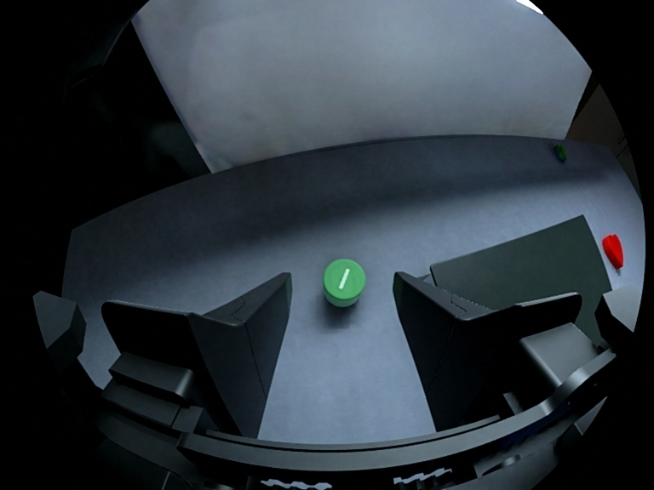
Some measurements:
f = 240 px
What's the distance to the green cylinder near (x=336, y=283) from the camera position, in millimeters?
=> 155
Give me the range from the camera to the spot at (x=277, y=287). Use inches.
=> 3.4
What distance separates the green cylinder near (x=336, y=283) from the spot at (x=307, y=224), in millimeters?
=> 70
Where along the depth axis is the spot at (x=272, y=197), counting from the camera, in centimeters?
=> 21.8
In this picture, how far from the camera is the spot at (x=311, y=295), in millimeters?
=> 180
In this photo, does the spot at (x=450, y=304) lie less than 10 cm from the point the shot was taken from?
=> yes
